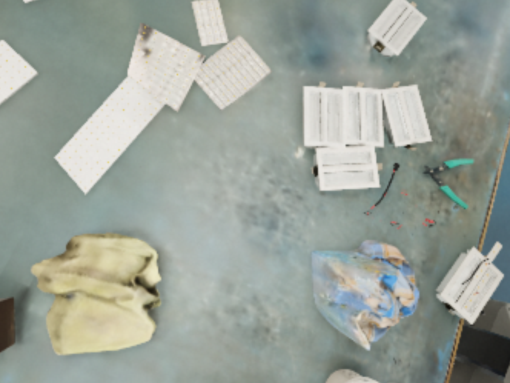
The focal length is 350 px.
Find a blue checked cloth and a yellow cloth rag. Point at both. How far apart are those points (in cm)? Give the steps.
Blue checked cloth: pixel (384, 294), depth ≈ 70.2 cm
Yellow cloth rag: pixel (94, 311), depth ≈ 71.4 cm
Offset in the image plane ≈ 59.6 cm
Depth offset = 71.4 − 70.2 = 1.2 cm
Total distance = √(offset in the image plane² + depth offset²) = √(59.6² + 1.2²) = 59.6 cm
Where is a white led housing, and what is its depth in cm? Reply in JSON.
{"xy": [466, 294], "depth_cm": 83.0}
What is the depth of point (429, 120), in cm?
93.7
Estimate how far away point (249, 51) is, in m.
0.890
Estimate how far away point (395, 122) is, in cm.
89.1
